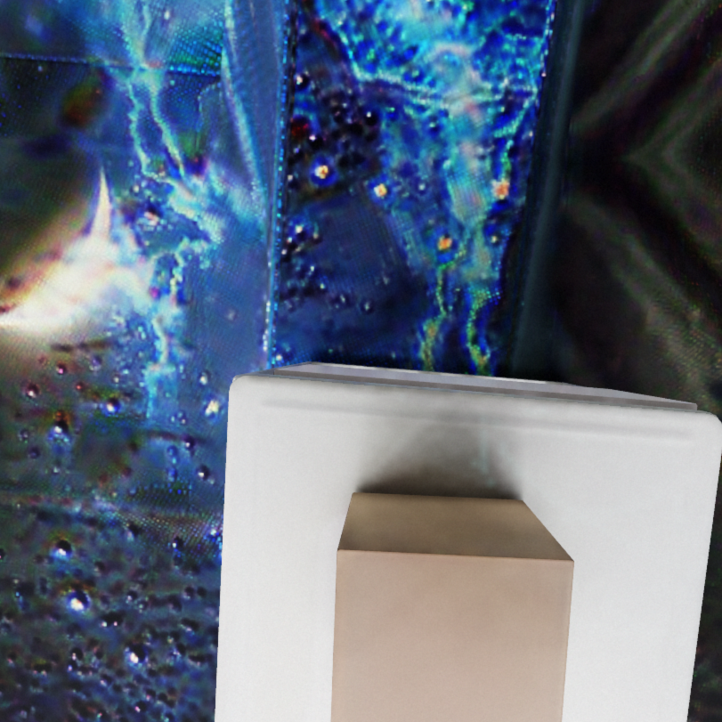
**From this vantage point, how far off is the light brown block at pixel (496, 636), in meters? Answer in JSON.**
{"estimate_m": 0.147}

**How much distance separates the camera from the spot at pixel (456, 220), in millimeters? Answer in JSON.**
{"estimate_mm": 400}

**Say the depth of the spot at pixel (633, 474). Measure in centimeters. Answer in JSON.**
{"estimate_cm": 20.3}

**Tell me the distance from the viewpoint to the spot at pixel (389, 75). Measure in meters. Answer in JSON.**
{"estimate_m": 0.401}

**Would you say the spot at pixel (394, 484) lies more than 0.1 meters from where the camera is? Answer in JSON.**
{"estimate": true}

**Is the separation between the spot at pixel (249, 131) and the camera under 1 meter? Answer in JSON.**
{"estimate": true}

